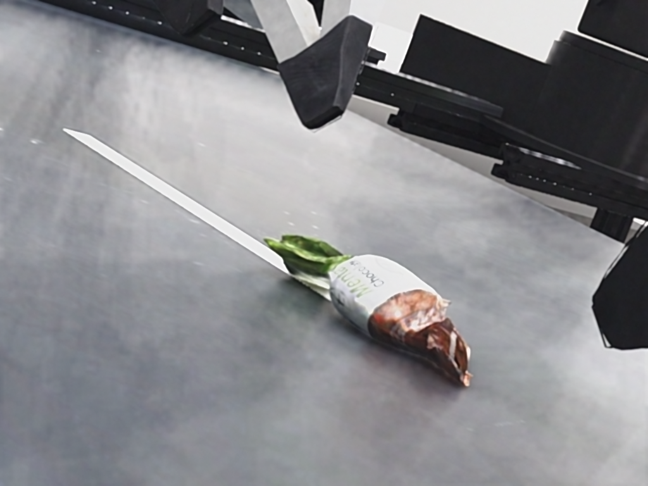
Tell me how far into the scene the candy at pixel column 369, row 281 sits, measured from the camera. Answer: 36.4 cm
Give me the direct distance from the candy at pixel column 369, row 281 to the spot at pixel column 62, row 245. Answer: 6.8 cm
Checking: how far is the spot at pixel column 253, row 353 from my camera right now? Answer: 31.3 cm
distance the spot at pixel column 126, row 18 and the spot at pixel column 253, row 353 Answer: 59.7 cm
